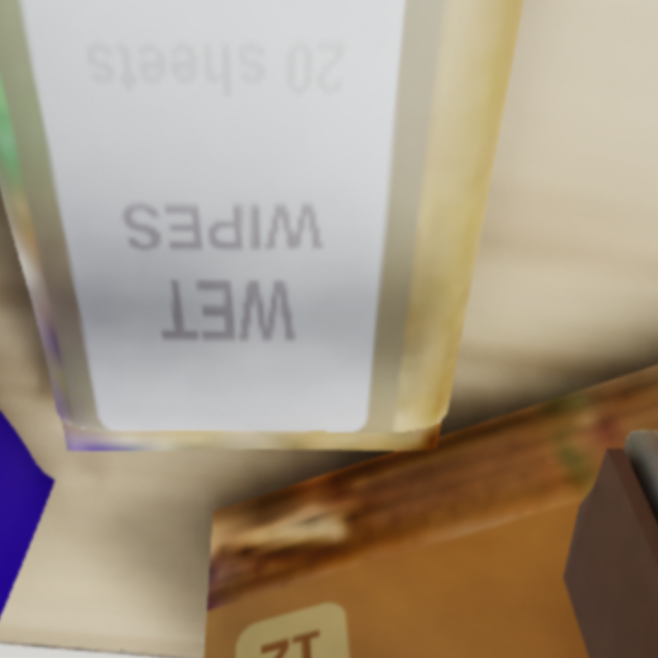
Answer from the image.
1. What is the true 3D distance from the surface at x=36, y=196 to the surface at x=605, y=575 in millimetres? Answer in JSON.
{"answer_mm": 94}
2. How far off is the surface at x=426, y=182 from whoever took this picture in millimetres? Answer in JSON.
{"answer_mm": 129}
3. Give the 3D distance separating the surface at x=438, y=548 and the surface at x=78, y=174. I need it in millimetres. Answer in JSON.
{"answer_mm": 105}
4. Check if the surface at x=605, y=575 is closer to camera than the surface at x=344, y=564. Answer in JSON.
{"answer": true}
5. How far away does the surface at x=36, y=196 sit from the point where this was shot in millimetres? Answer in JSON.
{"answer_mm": 127}
